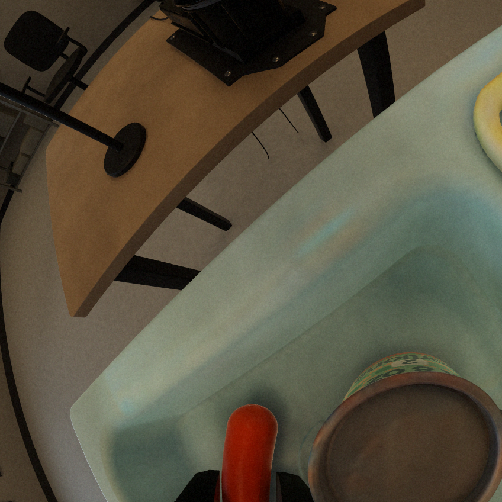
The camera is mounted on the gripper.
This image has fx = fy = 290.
**Question:** The gripper tips — how far from the surface at [174, 470]?
A) 29 mm B) 95 mm C) 52 mm
**Answer:** C

**Question:** So is the surface at [103, 247] left of the fingers, or right of them?
A) left B) right
**Answer:** A

**Question:** Tell me the sideways offset of the surface at [215, 95] relative to the end effector.
A) left by 35 mm B) right by 35 mm
**Answer:** A

**Question:** Tell me whether the jaws would still fall short of the surface at [103, 247] once pushed 70 mm along their axis.
A) Yes B) No
**Answer:** A

**Question:** Is moving up or moving down in the wrist cam view what aims the gripper at the surface at [103, 247]?
A) up B) down
**Answer:** A

**Question:** How far away from the viewer does the surface at [215, 95] sit?
A) 253 mm B) 157 mm
**Answer:** A

**Question:** you need to point at the surface at [215, 95] - up or down in your camera picture?
A) down B) up
**Answer:** B

